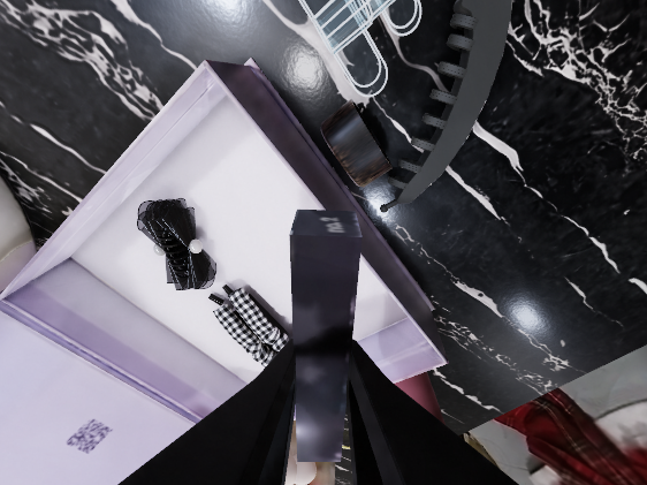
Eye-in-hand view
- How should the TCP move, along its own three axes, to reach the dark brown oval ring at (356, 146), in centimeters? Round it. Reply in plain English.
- The TCP reaches the dark brown oval ring at (356, 146) after a tool-frame translation of 2 centimeters right, 7 centimeters up and 8 centimeters forward.
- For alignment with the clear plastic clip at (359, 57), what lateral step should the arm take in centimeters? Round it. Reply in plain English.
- Seen from the wrist camera, the clear plastic clip at (359, 57) is offset from the fingertips by 2 centimeters right.
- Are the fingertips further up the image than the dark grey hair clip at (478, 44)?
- No.
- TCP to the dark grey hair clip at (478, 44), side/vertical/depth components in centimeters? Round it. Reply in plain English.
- Relative to the gripper's fingertips, the dark grey hair clip at (478, 44) is positioned 8 centimeters right, 12 centimeters up and 8 centimeters forward.
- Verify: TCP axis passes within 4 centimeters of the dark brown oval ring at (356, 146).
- no
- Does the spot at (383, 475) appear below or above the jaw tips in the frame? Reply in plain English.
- In the frame, the spot at (383, 475) is below the jaw tips.
